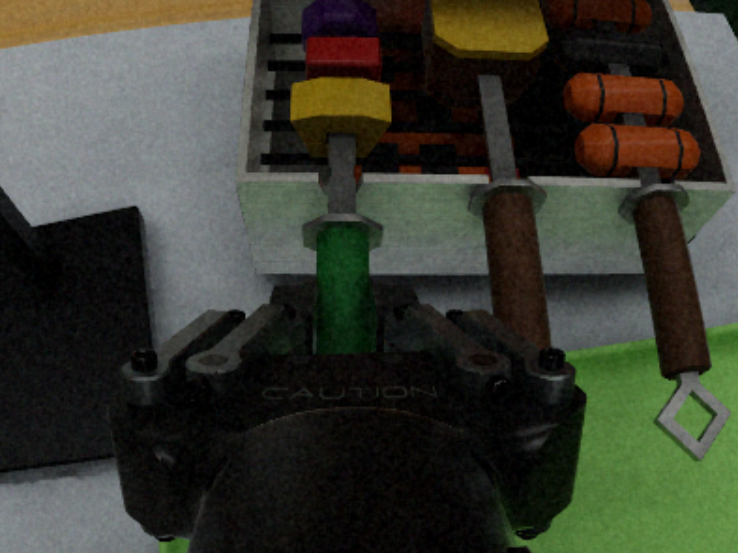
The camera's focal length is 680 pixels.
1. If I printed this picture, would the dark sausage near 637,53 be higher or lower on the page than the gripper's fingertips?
higher
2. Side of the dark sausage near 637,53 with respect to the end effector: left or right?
right
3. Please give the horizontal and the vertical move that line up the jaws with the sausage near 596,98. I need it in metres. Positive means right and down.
0.105, -0.067
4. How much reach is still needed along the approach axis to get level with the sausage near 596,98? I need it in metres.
0.038
